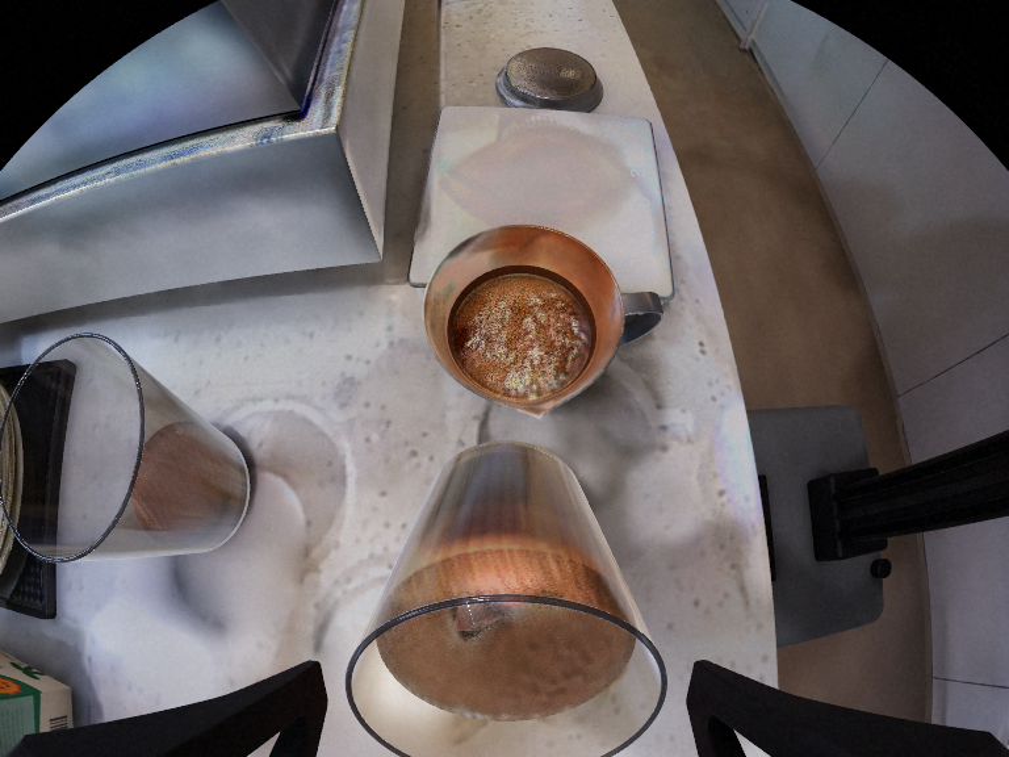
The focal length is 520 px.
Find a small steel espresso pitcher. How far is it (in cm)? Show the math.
Location: (507, 314)
Edges: (442, 258), (604, 370)
Apparent size = sqrt((604 - 442)^2 + (370 - 258)^2) = 197 px
True size: about 7.4 cm
Depth = focal length * true size / apparent size = 520 * 7.4 / 197 = 19.5 cm
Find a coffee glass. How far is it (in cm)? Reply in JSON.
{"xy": [501, 630], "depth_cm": 12.3}
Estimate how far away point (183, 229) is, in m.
0.167
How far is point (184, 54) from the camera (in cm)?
10.7
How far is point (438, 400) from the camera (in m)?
0.229
